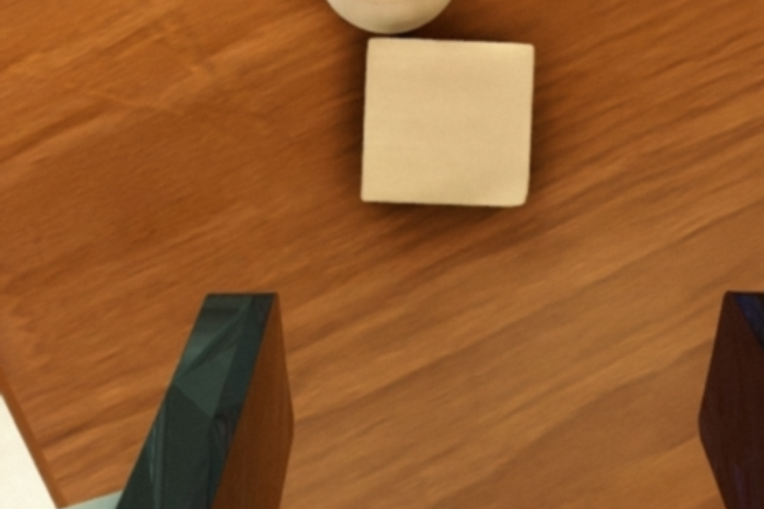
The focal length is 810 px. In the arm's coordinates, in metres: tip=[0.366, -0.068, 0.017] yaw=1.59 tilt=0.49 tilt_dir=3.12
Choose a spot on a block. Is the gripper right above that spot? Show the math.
Block: pixel (416, 114)
Going straight down, the gripper lands at: (466, 269)
Error right in the image ~ -0.009 m
Error up in the image ~ 0.029 m
Image right, in the arm's axes = (cos(yaw), sin(yaw)) = (cos(1.59), sin(1.59)) = (-0.019, 1.000)
Image up, in the arm's axes = (-sin(yaw), cos(yaw)) = (-1.000, -0.019)
Move = error right * image right + error up * image up = -0.009 * (-0.019, 1.000) + 0.029 * (-1.000, -0.019) = (-0.029, -0.010) m
New position = tip + move = (0.366, -0.068) + (-0.029, -0.010) = (0.337, -0.078) m
Length of the move = sqrt((-0.029)**2 + (-0.010)**2) = 0.031 m
Lined up (within 0.02 m)? 0.031 >= 0.02, so no
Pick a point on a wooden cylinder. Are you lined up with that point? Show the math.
Wooden cylinder: pixel (405, 8)
Going straight down, the gripper lands at: (466, 269)
Error right in the image ~ -0.011 m
Error up in the image ~ 0.046 m
Image right, in the arm's axes = (cos(yaw), sin(yaw)) = (cos(1.59), sin(1.59)) = (-0.019, 1.000)
Image up, in the arm's axes = (-sin(yaw), cos(yaw)) = (-1.000, -0.019)
Move = error right * image right + error up * image up = -0.011 * (-0.019, 1.000) + 0.046 * (-1.000, -0.019) = (-0.046, -0.012) m
New position = tip + move = (0.366, -0.068) + (-0.046, -0.012) = (0.320, -0.080) m
Length of the move = sqrt((-0.046)**2 + (-0.012)**2) = 0.048 m
Lined up (within 0.02 m)? 0.048 >= 0.02, so no
